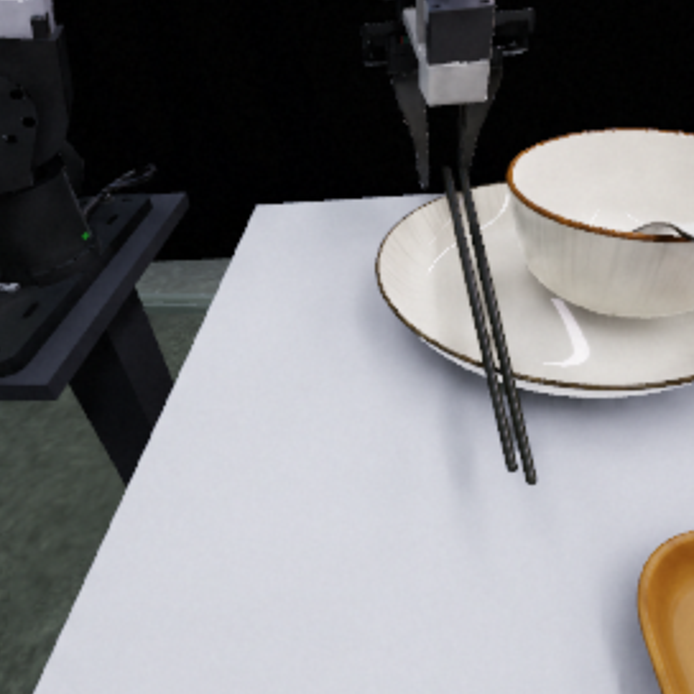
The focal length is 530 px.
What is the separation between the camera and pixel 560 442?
0.741 ft

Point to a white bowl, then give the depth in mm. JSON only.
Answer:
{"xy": [572, 213], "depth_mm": 302}

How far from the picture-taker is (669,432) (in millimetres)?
225

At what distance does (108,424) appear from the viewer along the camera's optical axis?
42.4 cm

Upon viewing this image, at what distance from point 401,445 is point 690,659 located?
0.110 metres

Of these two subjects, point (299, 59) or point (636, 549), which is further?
point (299, 59)

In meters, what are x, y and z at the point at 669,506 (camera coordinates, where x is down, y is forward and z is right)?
(0.055, 0.202, 0.114)

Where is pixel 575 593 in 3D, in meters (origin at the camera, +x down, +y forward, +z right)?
(0.077, 0.183, 0.072)

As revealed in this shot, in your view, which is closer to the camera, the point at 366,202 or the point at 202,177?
the point at 366,202

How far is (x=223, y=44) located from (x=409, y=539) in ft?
3.691

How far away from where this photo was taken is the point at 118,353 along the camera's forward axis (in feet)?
1.218

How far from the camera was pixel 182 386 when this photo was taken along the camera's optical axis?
27.0cm

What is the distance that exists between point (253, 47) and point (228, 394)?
1026 mm

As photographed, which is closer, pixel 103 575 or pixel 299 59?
pixel 103 575

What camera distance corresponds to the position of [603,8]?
0.954 m

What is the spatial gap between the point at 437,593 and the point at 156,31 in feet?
3.926

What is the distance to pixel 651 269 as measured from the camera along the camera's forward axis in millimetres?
214

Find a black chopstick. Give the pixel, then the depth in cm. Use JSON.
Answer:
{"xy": [493, 378], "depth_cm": 20.7}

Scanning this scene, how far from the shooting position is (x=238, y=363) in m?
0.279
